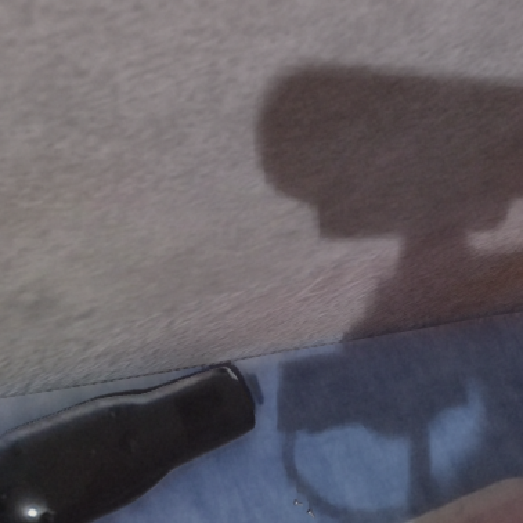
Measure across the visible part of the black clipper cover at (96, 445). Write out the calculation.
Actual size: about 4.4 cm
Edge pixels: (81, 405), (120, 509)
Size in pixels = sqrt((120 - 81)^2 + (509 - 405)^2) = 111 px
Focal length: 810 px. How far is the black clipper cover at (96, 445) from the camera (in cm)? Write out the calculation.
Distance from the camera = focal length * actual size / size in pixels = 810 * 4.4 / 111 = 32.1 cm
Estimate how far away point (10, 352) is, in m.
0.296
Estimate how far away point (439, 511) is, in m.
0.401
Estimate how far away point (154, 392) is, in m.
0.356
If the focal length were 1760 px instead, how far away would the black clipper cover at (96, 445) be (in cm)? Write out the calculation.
Distance from the camera = focal length * actual size / size in pixels = 1760 * 4.4 / 111 = 69.8 cm
